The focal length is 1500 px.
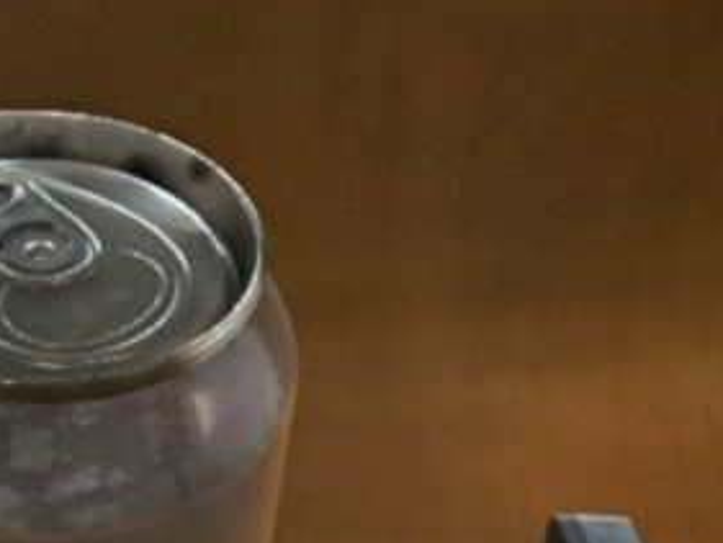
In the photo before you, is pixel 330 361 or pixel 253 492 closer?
pixel 253 492

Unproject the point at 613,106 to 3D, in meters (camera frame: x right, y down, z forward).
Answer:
(0.046, -0.030, 0.288)

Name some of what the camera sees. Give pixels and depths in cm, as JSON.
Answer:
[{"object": "grey can", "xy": [3, 472], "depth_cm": 15.7}]

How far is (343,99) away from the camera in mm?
272

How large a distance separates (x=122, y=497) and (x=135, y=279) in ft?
0.09

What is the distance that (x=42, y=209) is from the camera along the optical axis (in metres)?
0.18

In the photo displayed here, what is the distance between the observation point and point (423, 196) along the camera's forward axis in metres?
0.29

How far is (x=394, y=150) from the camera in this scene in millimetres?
282

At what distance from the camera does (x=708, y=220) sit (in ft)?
1.01

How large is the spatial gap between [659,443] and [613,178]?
5.7cm

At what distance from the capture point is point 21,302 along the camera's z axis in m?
0.17

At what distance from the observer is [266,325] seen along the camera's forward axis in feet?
0.59

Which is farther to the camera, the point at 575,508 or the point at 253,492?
the point at 575,508

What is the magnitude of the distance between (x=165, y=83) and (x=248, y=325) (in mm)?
97

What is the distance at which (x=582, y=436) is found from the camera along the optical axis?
1.018ft

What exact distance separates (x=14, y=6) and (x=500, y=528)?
140 mm

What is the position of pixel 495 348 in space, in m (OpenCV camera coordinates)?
(0.027, 0.016, 0.306)
